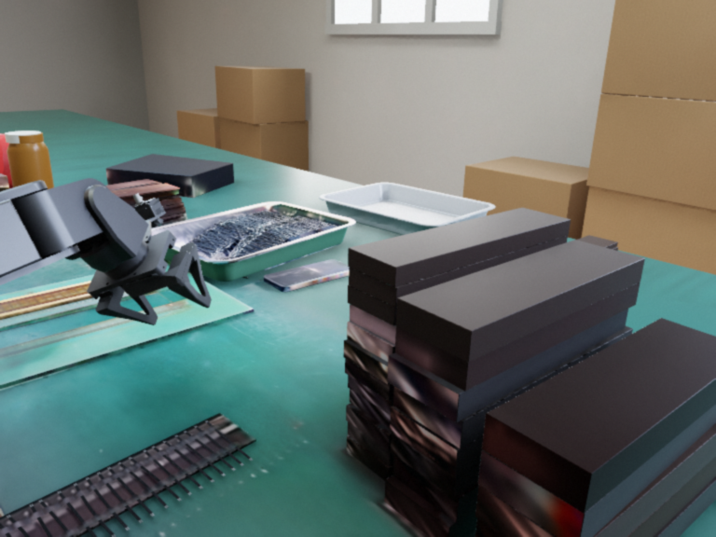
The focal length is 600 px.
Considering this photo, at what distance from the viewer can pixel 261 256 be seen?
3.499 ft

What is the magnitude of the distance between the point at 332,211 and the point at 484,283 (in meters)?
0.967

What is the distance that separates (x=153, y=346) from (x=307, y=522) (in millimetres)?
394

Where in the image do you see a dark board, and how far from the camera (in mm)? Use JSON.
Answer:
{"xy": [211, 445], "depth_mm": 610}

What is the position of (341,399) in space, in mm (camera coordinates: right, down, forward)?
(-19, 153, 702)

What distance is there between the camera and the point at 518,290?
0.495 metres

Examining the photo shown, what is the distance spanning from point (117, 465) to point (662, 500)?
1.571 ft

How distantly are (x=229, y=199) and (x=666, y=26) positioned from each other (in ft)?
5.000

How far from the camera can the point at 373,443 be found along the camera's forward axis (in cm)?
57.5

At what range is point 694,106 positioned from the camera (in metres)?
1.945

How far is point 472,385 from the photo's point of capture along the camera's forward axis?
1.457 ft

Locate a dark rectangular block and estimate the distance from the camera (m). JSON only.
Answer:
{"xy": [576, 323], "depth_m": 0.527}

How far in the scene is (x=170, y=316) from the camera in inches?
35.12

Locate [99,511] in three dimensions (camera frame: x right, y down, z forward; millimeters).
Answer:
(-225, 211, 521)

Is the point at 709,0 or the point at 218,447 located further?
the point at 709,0

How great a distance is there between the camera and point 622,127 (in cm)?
213.7

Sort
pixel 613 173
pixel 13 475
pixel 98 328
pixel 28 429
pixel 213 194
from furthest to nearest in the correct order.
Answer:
pixel 613 173 > pixel 213 194 > pixel 98 328 > pixel 28 429 > pixel 13 475

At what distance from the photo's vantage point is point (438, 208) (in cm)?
151.4

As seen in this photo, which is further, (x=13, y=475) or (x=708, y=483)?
(x=13, y=475)
